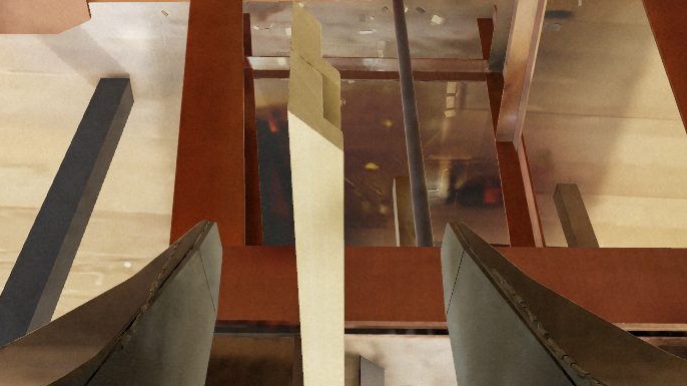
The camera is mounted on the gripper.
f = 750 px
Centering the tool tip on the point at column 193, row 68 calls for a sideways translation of 6.7 cm left.
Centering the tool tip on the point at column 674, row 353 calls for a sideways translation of 11.6 cm right.
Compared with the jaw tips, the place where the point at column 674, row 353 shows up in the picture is lower.
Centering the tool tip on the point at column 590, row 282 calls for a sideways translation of 9.2 cm right.
